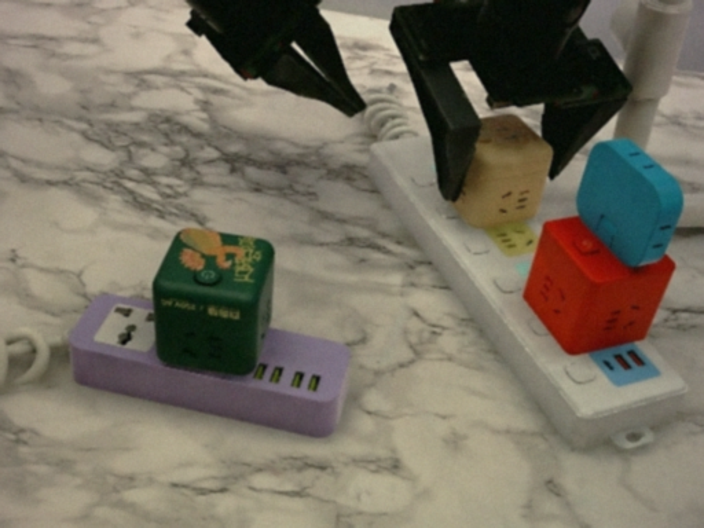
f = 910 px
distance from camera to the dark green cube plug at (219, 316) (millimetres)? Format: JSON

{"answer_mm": 478}

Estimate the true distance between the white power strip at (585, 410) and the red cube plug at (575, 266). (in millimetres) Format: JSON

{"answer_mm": 82}

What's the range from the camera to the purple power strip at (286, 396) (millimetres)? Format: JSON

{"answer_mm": 503}

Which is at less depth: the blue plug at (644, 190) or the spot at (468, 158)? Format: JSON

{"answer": "blue plug at (644, 190)"}

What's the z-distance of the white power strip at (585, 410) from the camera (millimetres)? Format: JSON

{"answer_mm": 513}

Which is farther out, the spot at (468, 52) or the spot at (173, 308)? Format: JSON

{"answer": "spot at (468, 52)"}

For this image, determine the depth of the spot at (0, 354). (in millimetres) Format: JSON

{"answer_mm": 515}

